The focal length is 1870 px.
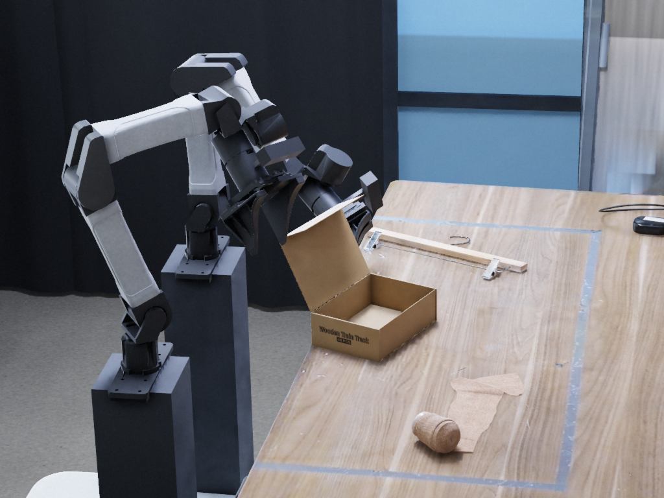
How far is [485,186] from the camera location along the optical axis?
4023 millimetres

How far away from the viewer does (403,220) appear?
3.85 metres

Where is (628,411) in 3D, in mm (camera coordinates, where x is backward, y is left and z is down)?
(-3067, -487, 267)

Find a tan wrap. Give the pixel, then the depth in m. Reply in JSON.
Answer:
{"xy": [467, 435], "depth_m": 2.998}

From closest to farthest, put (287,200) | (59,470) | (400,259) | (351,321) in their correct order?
(287,200), (351,321), (400,259), (59,470)

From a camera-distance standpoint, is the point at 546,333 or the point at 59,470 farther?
the point at 59,470

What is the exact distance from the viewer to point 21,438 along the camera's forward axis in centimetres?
481.0

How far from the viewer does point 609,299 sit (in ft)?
11.40

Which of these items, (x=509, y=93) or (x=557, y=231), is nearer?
(x=557, y=231)

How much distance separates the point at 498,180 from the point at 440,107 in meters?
0.26

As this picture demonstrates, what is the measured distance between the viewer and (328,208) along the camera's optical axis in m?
3.51

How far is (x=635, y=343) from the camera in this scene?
3.30m

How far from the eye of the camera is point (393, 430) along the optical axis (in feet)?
9.92

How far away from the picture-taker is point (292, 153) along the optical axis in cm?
309.5

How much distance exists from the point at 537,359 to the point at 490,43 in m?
1.96

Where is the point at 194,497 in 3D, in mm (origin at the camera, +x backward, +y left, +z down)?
(-3380, 248, 450)

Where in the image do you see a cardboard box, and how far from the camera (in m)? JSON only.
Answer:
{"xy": [389, 317], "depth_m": 3.414}

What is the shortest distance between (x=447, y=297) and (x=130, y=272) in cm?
66.5

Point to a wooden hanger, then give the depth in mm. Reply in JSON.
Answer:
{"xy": [487, 274], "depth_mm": 3565}

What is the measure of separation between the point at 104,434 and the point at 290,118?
2.17m
